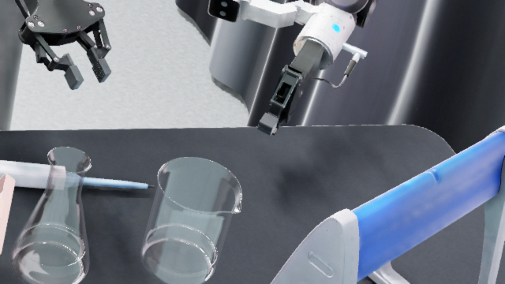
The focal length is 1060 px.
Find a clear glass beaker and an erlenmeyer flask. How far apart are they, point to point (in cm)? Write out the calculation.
Clear glass beaker: pixel (183, 239), depth ≈ 113.0 cm
Erlenmeyer flask: pixel (47, 250), depth ≈ 109.5 cm
Offset across the image ≈ 13.8 cm
Depth offset = 113.0 − 109.5 = 3.5 cm
Distance = √(offset across the image² + depth offset²) = √(13.8² + 3.5²) = 14.2 cm
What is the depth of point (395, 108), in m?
2.117
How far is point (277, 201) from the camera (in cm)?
134.8
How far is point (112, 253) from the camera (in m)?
1.193
